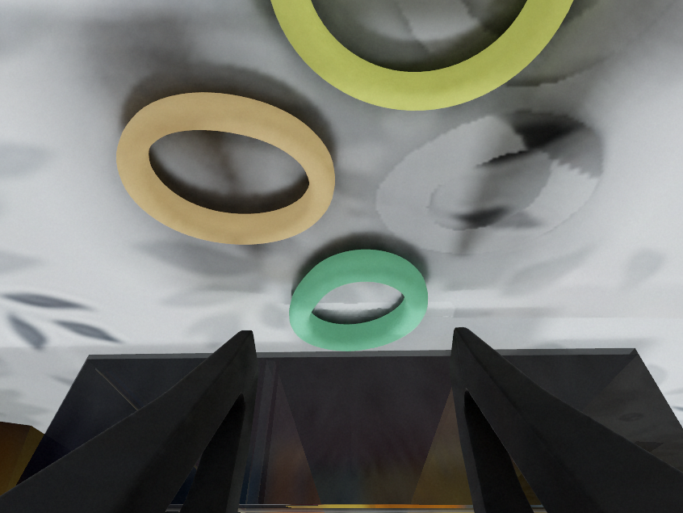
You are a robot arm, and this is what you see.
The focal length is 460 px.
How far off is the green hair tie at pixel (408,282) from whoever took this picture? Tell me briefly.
Close to 114mm.
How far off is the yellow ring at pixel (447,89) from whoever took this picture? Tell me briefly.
Close to 73mm.
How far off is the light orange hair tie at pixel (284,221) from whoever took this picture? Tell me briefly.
Close to 100mm.
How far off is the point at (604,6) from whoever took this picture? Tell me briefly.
Close to 69mm.
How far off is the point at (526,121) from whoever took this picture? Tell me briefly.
Close to 86mm.
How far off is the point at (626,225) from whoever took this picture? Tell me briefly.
Close to 108mm.
